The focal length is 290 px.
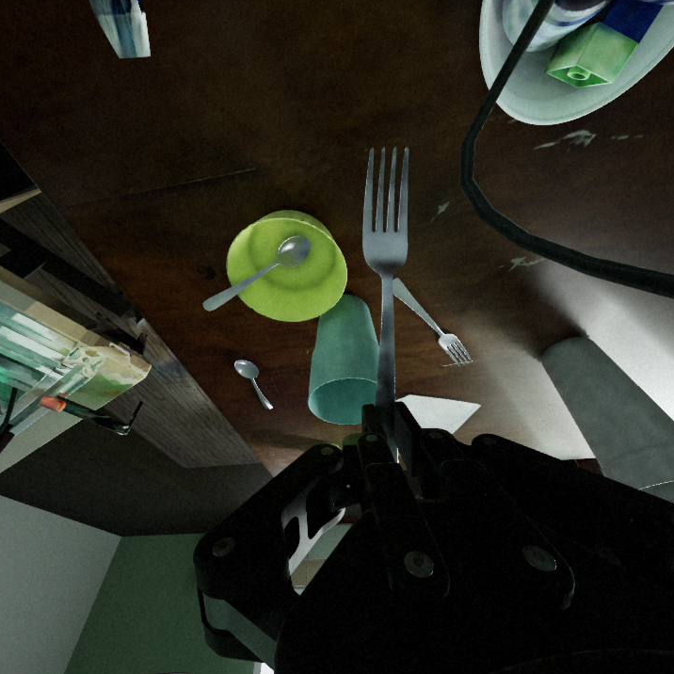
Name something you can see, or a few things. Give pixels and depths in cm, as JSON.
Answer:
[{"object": "green toy block", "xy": [604, 54], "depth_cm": 18.8}, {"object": "blue toy block", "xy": [624, 20], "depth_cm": 18.1}, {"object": "silver spoon", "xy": [296, 249], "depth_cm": 32.2}, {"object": "silver fork", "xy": [386, 250], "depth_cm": 16.2}]

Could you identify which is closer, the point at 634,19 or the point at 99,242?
the point at 634,19

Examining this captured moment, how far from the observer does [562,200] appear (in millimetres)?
302

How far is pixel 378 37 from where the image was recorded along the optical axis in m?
0.216

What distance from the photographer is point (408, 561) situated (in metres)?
0.061

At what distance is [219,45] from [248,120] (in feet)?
0.150

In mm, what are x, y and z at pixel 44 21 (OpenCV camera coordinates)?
(-206, -223, 203)

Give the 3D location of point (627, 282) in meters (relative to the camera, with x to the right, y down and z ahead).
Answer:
(0.065, -0.012, 0.068)

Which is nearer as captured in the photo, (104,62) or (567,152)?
(104,62)

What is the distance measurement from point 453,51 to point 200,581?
332 mm

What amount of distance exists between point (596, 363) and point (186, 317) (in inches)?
21.74

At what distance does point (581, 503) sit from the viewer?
8.9 centimetres

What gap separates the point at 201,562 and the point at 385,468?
5.4 centimetres

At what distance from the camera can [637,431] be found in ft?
1.095

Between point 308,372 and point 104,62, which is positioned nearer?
point 104,62

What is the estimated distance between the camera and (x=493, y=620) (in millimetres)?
56

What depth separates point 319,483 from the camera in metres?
0.108

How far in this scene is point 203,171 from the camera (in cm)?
27.2
